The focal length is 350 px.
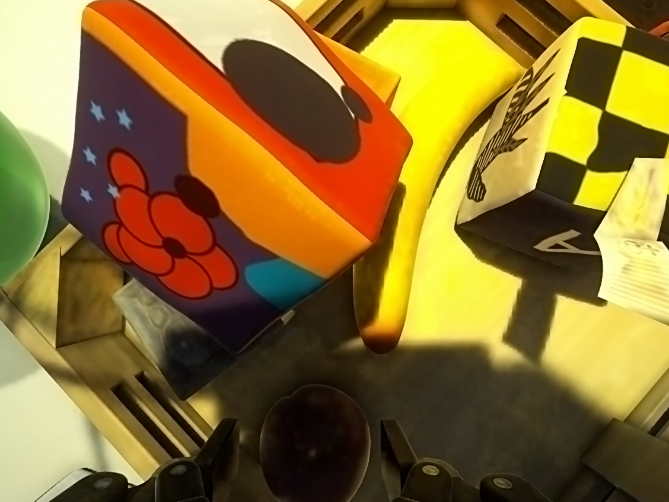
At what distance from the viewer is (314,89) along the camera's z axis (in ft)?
0.304

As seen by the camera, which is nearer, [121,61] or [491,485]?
[121,61]

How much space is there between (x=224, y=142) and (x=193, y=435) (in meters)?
0.174

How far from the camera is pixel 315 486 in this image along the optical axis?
0.474ft

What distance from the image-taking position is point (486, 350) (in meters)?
0.201

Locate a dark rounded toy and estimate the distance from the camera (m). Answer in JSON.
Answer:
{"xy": [330, 456], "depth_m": 0.147}

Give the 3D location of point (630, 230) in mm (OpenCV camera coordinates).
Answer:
(102, -7, 123)

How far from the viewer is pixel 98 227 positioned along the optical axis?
104 mm

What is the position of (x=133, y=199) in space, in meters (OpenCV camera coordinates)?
(-0.054, -0.014, 0.090)

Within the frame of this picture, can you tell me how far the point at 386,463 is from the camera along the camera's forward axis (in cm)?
13.3

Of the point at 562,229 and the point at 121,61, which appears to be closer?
the point at 121,61

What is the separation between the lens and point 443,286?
20.3 cm

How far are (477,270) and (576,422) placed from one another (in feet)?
0.321

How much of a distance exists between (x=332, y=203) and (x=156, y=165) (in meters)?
0.043

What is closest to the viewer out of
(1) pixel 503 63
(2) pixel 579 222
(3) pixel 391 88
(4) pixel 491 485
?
(4) pixel 491 485

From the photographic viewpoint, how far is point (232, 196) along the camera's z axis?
0.250 ft

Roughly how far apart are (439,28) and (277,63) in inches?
6.96

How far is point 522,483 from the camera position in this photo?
0.098 m
